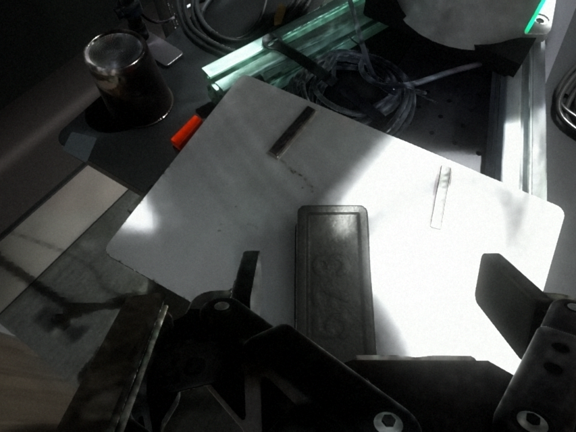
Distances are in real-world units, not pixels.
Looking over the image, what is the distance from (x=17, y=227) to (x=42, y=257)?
6.10 inches

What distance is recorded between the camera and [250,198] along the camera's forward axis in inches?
12.57

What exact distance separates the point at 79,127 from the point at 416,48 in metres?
0.382

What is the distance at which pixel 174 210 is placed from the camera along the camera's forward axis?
317 mm

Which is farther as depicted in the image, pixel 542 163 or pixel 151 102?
pixel 151 102

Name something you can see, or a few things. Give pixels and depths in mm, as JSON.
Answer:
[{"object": "grey cable coil", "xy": [407, 105], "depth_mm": 395}, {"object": "steel cup", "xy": [126, 86], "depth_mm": 379}]

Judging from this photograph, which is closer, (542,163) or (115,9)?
(542,163)

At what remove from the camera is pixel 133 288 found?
1274mm

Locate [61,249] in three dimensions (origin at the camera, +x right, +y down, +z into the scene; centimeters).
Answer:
(-73.2, 10.9, 133.9)

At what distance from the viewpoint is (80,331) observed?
3.988 ft

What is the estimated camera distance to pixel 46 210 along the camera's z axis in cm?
140.8

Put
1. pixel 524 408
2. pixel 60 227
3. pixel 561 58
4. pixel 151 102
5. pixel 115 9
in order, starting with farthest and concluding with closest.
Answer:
pixel 60 227 → pixel 561 58 → pixel 115 9 → pixel 151 102 → pixel 524 408

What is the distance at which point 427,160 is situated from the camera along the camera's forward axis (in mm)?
328

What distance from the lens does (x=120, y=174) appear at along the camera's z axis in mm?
398

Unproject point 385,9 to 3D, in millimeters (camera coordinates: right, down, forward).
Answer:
(102, -214, 410)

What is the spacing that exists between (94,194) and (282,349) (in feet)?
4.956

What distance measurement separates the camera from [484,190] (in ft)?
1.030

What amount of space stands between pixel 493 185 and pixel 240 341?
288 mm
